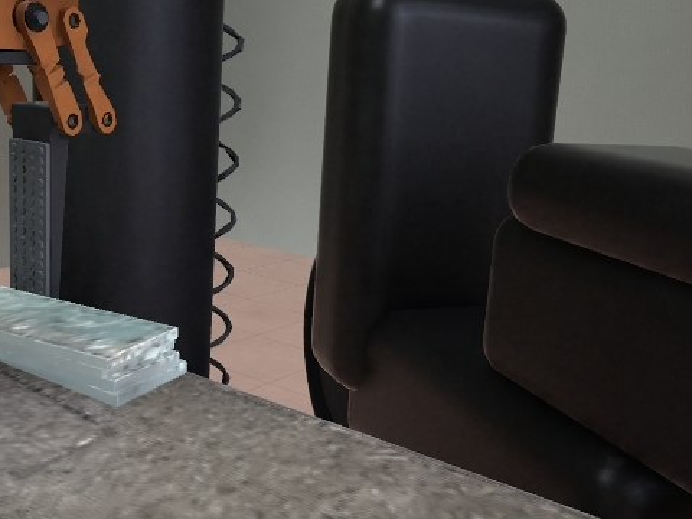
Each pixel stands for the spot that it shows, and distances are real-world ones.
dist the spot at pixel (411, 165) to the spot at pixel (30, 258)? They're about 1113 mm apart.
How far is the spot at pixel (493, 336) from where the picture was taken? Approximately 1184 mm.
What's the distance from my viewpoint to the spot at pixel (45, 348)? 291 mm or so.
Length of the straight line joining the spot at pixel (493, 336) and the spot at pixel (45, 348)? Straight line: 942 mm.
The spot at pixel (689, 237) — depth? 840 mm or so.
